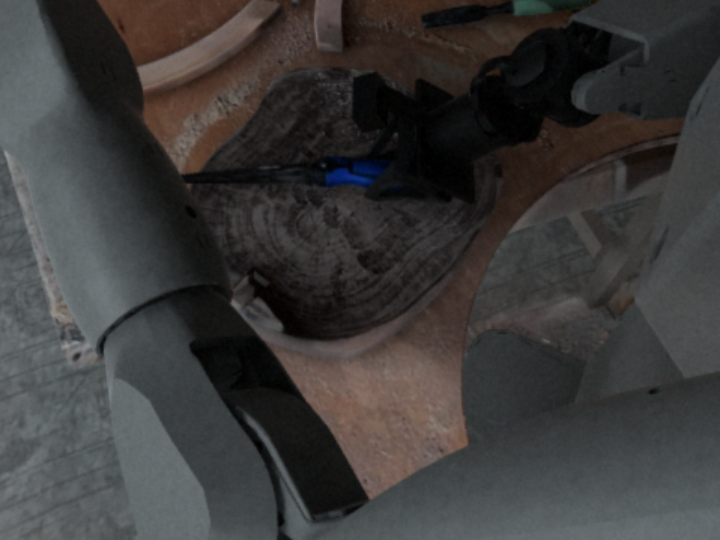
What depth would a depth sensor at the camera report for the blue handled hand saw at (331, 167)? (Unit: centimeters)
The blue handled hand saw at (331, 167) sits 89.2 centimeters from the camera.
Which one's further back, the spot at pixel (653, 498) or the spot at pixel (178, 421)?
Out of the spot at pixel (653, 498) and the spot at pixel (178, 421), the one further from the camera is the spot at pixel (178, 421).
Of the spot at pixel (187, 53) and the spot at pixel (435, 485), is the latter farther from the camera?
no
Under 30 centimeters from the camera, the spot at pixel (104, 142)?
no
How far is the spot at pixel (211, 291) from where the picture was taken? (Unit: centimeters)
The depth of the spot at pixel (211, 291) is 57.4 centimeters.
please estimate depth for the spot at pixel (708, 218)
(Unit: centimeters)
From where the picture was taken, the spot at pixel (708, 218) is about 55.2 centimeters away.
Calculate the distance from the blue handled hand saw at (331, 167) to the spot at pixel (653, 498). (Unit: centimeters)
Going straight from the blue handled hand saw at (331, 167) to the spot at pixel (653, 498) covers 56.3 centimeters.
